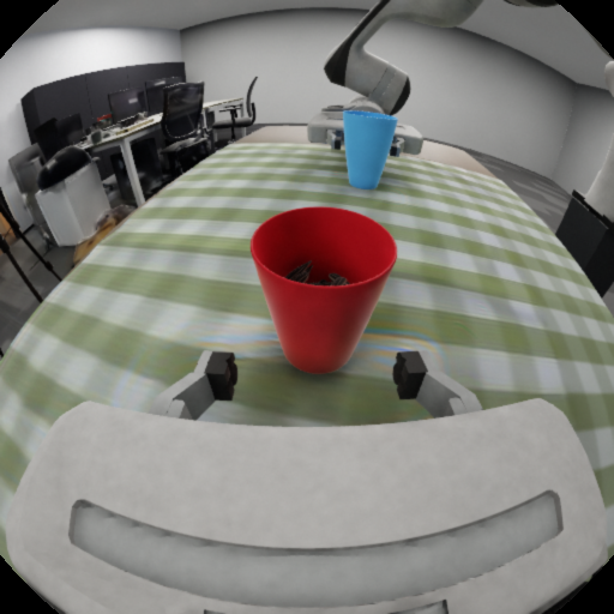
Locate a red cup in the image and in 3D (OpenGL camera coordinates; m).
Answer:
(327,238), at (0.012, 0.040, -0.153)

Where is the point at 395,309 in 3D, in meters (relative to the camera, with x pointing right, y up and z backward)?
(0.068, -0.002, -0.202)

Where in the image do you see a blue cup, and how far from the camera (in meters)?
(371, 137), 0.293 meters

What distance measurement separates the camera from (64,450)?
0.056m

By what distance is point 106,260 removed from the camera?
0.251 metres

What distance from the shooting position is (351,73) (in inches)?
14.96

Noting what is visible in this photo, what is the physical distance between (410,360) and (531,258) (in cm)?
30.4

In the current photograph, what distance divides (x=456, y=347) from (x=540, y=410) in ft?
0.352

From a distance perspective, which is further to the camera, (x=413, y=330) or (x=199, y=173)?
(x=199, y=173)

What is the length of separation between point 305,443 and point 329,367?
8.5 cm

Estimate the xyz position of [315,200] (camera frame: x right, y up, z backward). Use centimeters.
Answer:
(1.2, 13.7, -33.3)

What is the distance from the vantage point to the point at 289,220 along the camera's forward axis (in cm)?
14.1

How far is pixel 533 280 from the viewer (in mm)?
235

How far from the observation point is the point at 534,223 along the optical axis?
0.347 meters

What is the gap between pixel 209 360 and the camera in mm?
115

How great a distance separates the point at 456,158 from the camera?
1.968 feet

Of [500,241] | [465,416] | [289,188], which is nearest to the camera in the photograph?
[465,416]

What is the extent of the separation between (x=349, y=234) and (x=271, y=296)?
6.2cm

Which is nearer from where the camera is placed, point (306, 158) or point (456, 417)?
point (456, 417)

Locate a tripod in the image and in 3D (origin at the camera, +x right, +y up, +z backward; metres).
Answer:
(47, 264), at (-1.183, 0.194, -0.825)
